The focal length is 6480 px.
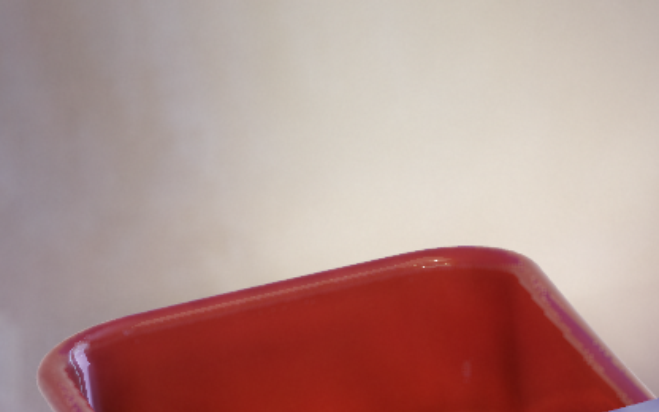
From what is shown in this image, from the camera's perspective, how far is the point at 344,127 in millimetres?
668

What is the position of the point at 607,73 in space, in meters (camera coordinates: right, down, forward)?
(0.028, -0.014, 0.663)

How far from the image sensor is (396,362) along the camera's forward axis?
62.8 centimetres

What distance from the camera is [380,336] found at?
627 mm

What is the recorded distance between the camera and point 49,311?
66.1 cm

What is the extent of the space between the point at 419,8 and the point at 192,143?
2.7cm

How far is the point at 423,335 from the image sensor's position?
24.72 inches

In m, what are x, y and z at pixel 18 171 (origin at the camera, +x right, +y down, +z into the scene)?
(-0.032, -0.003, 0.662)

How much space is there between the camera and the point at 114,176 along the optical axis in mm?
665

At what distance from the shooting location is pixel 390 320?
62.7 cm

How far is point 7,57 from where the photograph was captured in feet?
2.173

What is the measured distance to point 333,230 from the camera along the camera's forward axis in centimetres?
66.7

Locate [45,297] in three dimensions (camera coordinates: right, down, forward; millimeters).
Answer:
(-29, 9, 661)
